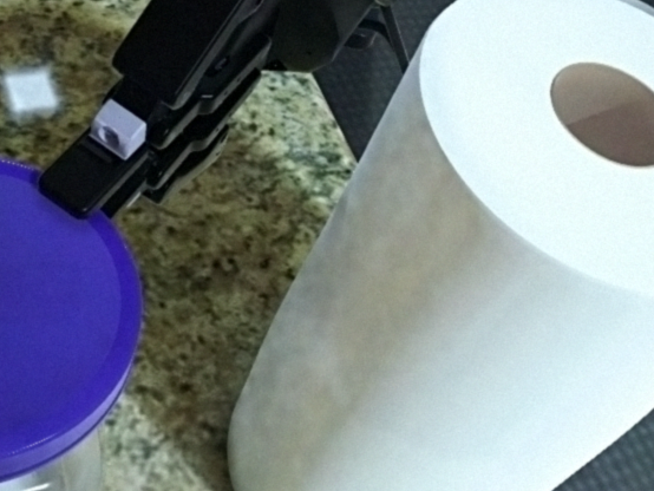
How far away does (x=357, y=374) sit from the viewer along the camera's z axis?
385mm

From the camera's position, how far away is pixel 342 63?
2.15 meters

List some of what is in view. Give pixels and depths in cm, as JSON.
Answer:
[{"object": "white paper towel roll", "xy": [527, 300], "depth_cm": 31.2}]

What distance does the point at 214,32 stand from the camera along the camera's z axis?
0.35 m

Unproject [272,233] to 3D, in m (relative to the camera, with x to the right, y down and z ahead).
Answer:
(-0.033, -0.008, 0.627)

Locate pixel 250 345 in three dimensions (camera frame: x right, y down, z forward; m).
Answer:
(-0.042, 0.055, 0.579)

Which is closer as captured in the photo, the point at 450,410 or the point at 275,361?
the point at 450,410

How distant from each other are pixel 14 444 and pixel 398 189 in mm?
141

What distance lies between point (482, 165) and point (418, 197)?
0.03 m

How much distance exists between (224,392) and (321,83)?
5.227 feet

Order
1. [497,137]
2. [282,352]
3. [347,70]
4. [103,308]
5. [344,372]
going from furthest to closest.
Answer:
[347,70]
[282,352]
[344,372]
[103,308]
[497,137]

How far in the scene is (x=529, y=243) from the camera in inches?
11.68

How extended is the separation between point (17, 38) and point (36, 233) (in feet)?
1.12

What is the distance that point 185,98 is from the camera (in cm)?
36.1

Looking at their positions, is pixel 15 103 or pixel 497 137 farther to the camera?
pixel 15 103

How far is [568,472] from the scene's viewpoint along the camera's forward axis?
425 mm

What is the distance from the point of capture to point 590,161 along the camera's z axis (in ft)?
1.06

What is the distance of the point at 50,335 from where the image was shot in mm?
333
